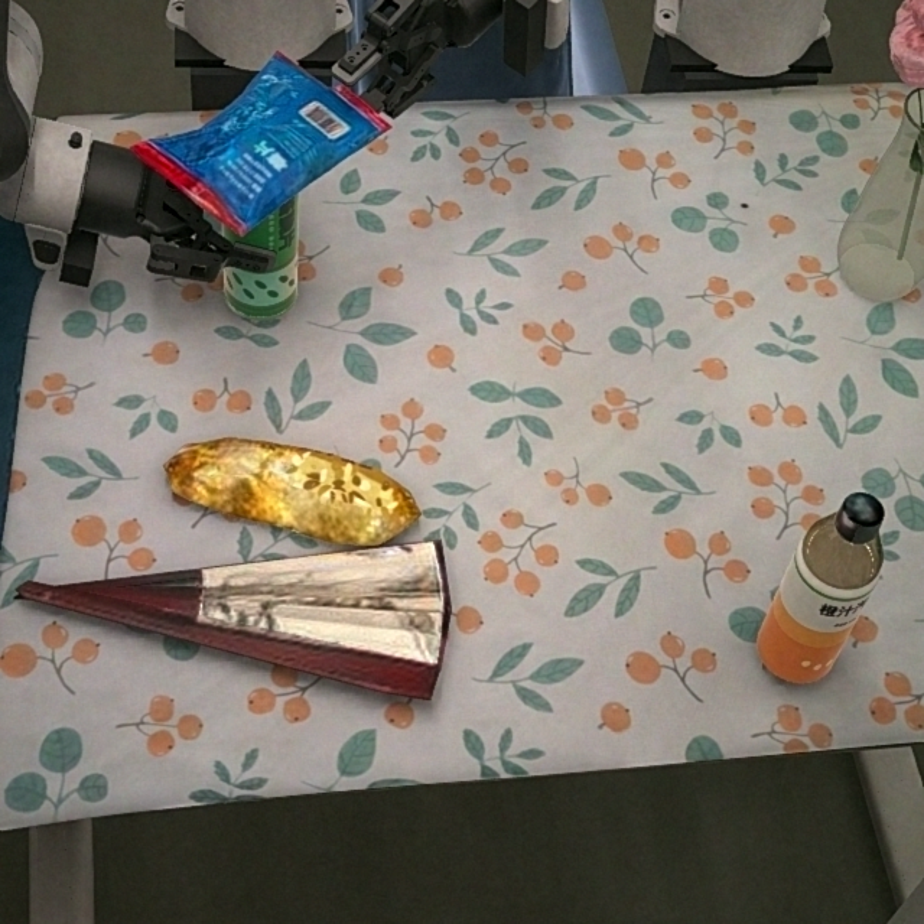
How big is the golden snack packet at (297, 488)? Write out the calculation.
Actual size ≈ 20.6 cm
Opposite edges: (173, 454), (414, 521)
Size in the image = sqrt((414 - 173)^2 + (521 - 454)^2) = 250 px
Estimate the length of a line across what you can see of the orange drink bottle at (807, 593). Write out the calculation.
Actual size ≈ 6.3 cm
Opposite edges: (781, 580), (857, 619)
Size in the image = sqrt((857 - 781)^2 + (619 - 580)^2) = 85 px
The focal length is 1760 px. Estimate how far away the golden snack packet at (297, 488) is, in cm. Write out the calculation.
Depth = focal length * actual size / size in the image = 1760 * 20.6 / 250 = 145.0 cm
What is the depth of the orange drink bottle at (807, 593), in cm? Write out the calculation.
Depth = focal length * actual size / size in the image = 1760 * 6.3 / 85 = 130.4 cm
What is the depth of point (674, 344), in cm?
159.1
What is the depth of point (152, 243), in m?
1.454
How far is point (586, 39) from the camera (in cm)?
232.8
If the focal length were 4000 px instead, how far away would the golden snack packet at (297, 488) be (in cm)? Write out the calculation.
Depth = focal length * actual size / size in the image = 4000 * 20.6 / 250 = 329.6 cm
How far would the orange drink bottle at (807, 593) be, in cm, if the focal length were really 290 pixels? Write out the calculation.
Depth = focal length * actual size / size in the image = 290 * 6.3 / 85 = 21.5 cm
